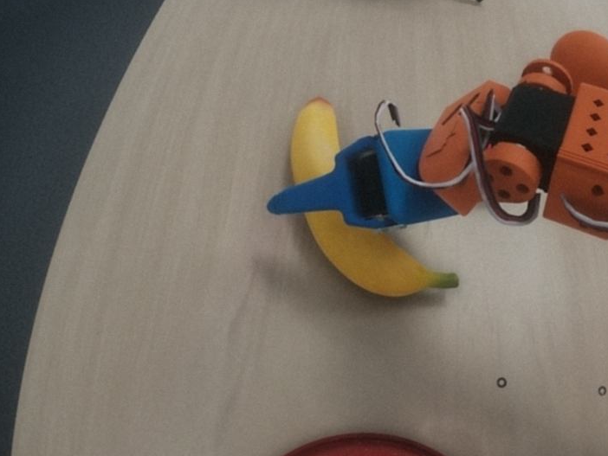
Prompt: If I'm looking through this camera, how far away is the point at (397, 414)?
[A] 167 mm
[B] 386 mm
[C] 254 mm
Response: C

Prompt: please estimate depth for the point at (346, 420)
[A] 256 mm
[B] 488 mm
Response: A

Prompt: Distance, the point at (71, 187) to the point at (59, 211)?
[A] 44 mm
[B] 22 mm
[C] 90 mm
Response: C

